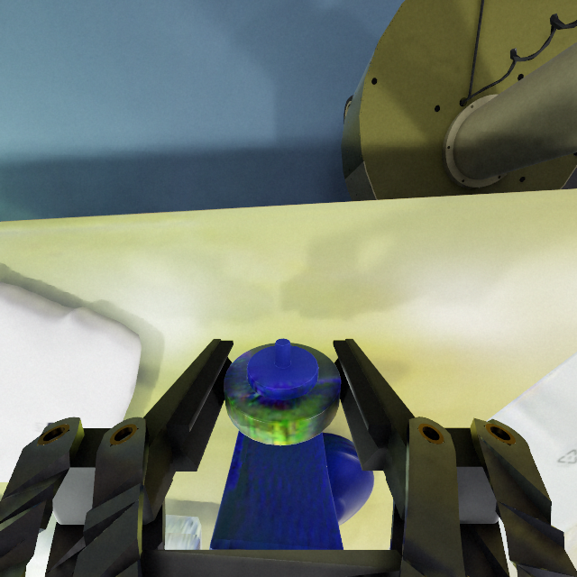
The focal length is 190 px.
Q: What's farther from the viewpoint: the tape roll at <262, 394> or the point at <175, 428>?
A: tape roll at <262, 394>
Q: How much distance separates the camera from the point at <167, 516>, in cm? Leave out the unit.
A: 21.7
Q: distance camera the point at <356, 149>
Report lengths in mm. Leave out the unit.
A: 500
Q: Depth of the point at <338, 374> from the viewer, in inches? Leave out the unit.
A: 4.0
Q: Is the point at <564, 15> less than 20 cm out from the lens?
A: No
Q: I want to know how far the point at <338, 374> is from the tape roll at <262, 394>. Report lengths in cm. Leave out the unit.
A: 4.0
